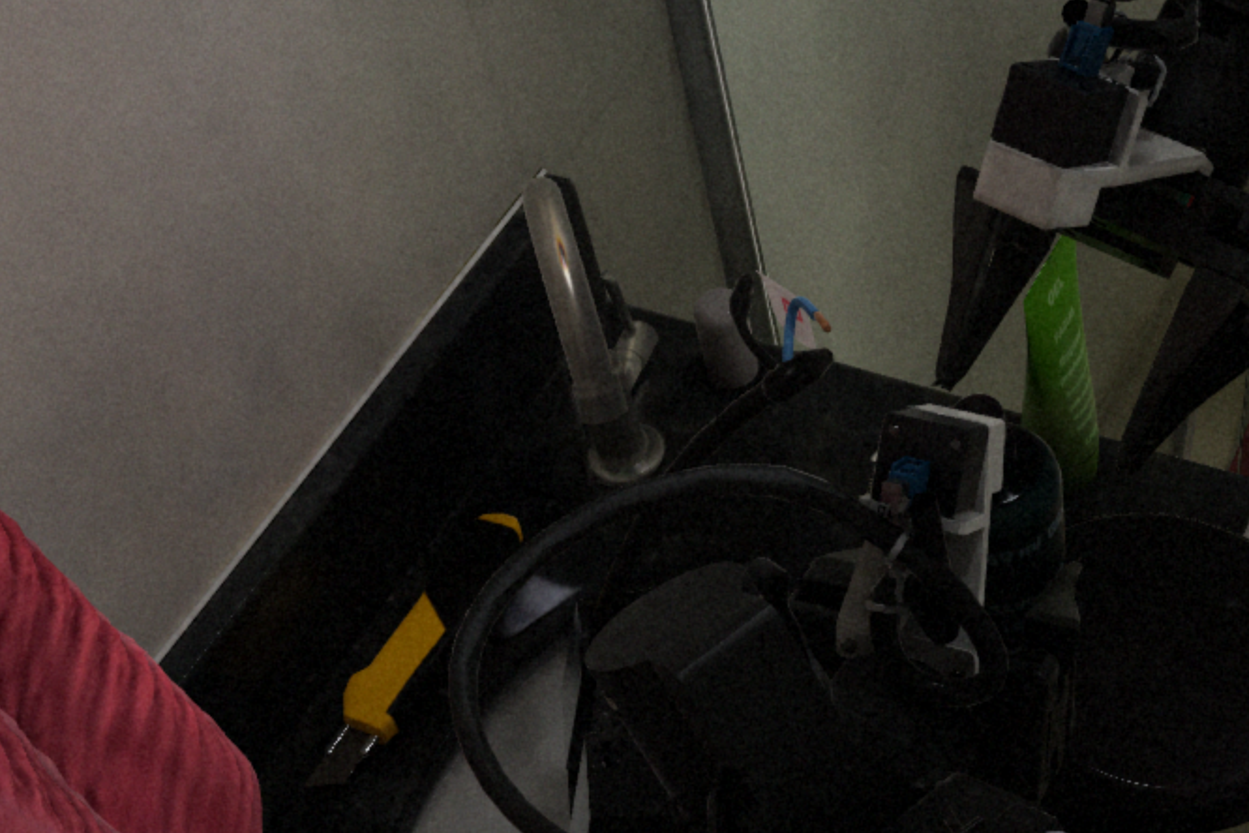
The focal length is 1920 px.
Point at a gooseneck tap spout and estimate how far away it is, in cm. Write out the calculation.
Pixel: (565, 304)
Endpoints: (536, 176), (606, 421)
Size in pixels = √((606 - 536)² + (421 - 176)²) = 255 px
True size ≈ 11.6 cm
Depth = focal length × true size / size in pixels = 1920 × 11.6 / 255 = 87.3 cm
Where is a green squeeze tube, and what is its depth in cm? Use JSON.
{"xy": [1066, 426], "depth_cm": 95.1}
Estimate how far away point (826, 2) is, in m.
1.310
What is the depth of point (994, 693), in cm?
63.3
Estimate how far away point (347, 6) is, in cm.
86.7
